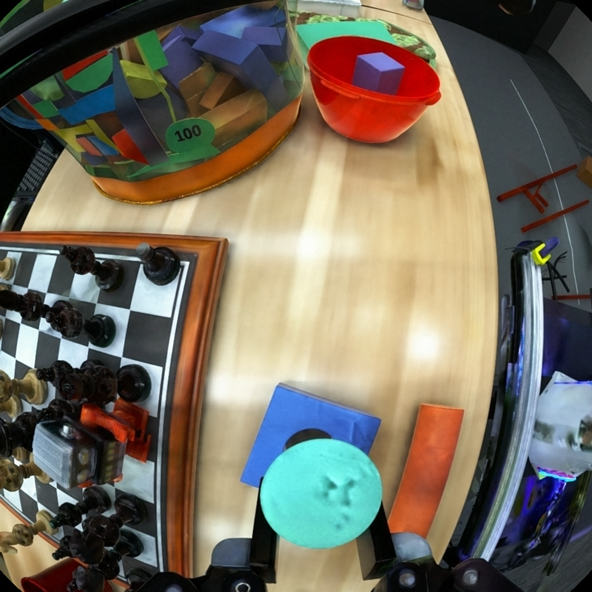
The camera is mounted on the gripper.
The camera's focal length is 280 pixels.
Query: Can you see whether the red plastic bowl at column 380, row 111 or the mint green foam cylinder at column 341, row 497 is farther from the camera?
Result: the red plastic bowl
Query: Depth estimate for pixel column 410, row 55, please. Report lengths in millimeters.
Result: roughly 215mm
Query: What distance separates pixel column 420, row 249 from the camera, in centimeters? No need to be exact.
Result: roughly 24cm
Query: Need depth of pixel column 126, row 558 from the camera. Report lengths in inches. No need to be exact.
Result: roughly 6in
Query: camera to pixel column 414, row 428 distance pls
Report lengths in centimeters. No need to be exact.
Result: roughly 20cm
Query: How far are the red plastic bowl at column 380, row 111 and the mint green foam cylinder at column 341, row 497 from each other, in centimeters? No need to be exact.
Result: roughly 27cm
